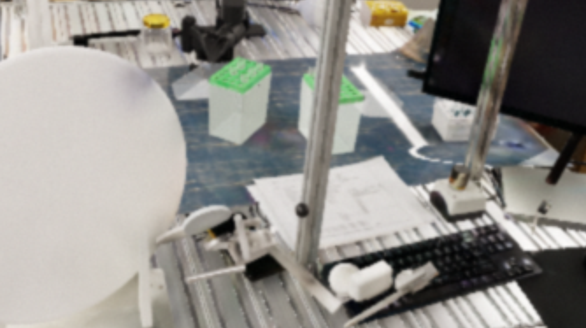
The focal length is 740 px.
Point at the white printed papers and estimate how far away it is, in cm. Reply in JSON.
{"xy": [364, 206], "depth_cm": 139.8}
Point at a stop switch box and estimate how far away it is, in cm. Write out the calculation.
Pixel: (458, 195)
Endpoints: (444, 179), (477, 218)
Size in the image = sqrt((477 - 444)**2 + (218 - 179)**2) = 51 px
Real size ~ 9.4 cm
Depth = focal length * real size / size in the image = 740 * 9.4 / 51 = 136.4 cm
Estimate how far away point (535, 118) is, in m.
1.363
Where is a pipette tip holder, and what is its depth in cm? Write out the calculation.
Pixel: (235, 123)
Endpoints: (174, 92), (266, 104)
Size in the image = sqrt((266 - 174)**2 + (104 - 92)**2) = 93 px
Real size ~ 20.0 cm
Depth = focal length * real size / size in the image = 740 * 20.0 / 93 = 159.1 cm
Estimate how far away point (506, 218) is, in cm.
139.3
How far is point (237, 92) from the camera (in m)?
1.509
